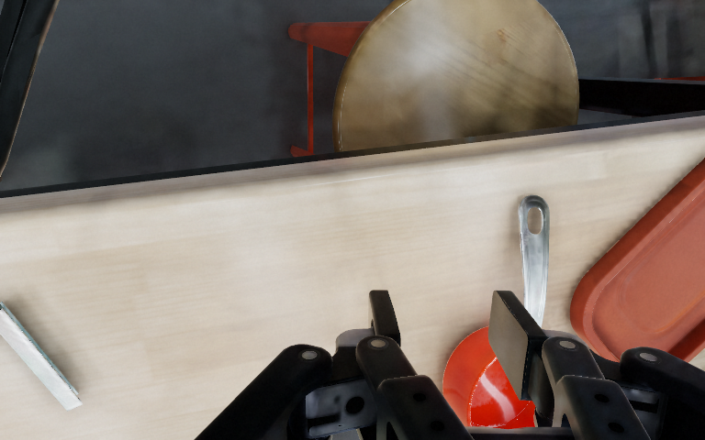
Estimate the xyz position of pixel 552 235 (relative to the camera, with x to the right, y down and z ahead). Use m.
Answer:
(0.119, 0.009, 0.268)

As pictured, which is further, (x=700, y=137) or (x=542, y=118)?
(x=542, y=118)

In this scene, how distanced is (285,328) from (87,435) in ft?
0.395

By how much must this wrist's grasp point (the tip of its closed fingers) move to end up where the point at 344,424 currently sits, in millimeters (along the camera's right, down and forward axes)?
(-34, 18, -52)

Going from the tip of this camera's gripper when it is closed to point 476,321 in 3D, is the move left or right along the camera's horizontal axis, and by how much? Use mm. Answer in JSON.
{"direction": "right", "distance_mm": 44}

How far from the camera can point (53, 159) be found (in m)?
1.082

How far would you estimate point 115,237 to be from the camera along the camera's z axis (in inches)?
8.37

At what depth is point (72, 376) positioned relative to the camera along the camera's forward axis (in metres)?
0.230

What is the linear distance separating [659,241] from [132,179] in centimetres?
34.7

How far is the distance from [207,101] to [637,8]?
3.974 ft

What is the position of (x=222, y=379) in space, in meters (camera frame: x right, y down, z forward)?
(-0.072, 0.089, 0.250)

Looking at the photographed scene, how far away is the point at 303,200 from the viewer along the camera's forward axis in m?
0.227

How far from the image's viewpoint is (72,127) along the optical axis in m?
1.068

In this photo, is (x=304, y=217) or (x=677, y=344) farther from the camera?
(x=677, y=344)

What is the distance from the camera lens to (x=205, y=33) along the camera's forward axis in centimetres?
106.3

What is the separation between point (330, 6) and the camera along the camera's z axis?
1.101 m

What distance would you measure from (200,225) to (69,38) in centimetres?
105.4

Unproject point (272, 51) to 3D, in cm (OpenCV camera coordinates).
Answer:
(-19.8, -41.5, 110.6)

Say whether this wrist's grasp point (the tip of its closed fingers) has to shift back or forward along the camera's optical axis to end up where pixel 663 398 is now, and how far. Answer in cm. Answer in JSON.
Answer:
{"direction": "back", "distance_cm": 5.6}

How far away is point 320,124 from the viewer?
3.894ft

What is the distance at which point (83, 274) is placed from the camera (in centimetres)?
21.5

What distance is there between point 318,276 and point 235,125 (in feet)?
3.219

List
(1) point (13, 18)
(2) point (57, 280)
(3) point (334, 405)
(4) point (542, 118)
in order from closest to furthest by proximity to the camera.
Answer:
(1) point (13, 18) < (3) point (334, 405) < (2) point (57, 280) < (4) point (542, 118)

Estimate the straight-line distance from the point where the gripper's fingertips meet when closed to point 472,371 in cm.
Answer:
9.7

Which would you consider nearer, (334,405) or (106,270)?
(334,405)

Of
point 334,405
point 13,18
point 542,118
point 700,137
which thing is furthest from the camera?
point 542,118

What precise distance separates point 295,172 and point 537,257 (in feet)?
0.463
